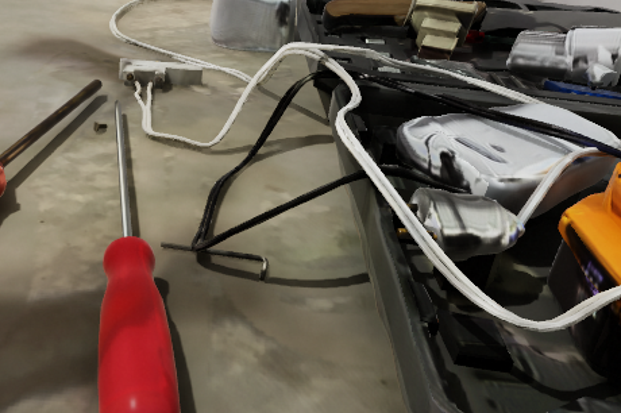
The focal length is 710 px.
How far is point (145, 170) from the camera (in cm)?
38.0
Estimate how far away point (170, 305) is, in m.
0.283
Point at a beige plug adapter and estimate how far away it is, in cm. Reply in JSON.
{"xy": [431, 35], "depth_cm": 54.7}
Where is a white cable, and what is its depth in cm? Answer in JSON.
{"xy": [396, 199], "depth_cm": 28.0}
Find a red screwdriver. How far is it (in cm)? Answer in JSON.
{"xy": [132, 346], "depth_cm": 22.6}
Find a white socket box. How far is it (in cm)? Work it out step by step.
Position in the image: (247, 2)
Endpoints: (212, 8), (295, 14)
Span in the image = √((295 - 212)² + (14 - 8)²) = 83 px
Actual span ≈ 6.8 cm
Distance = focal length × actual span / span in the image = 710 × 6.8 / 83 = 58.2 cm
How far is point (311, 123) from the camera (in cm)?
45.9
